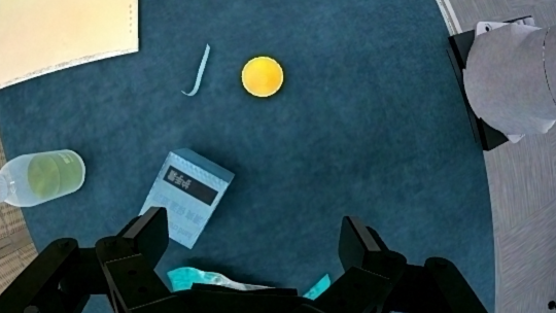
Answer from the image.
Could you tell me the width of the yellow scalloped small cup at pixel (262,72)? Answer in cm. 4.8
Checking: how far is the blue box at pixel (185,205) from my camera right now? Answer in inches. 12.4
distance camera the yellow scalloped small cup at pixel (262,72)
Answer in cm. 35.9
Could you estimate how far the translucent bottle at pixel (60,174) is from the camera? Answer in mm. 318
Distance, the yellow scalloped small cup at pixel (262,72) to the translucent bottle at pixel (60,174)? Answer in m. 0.276
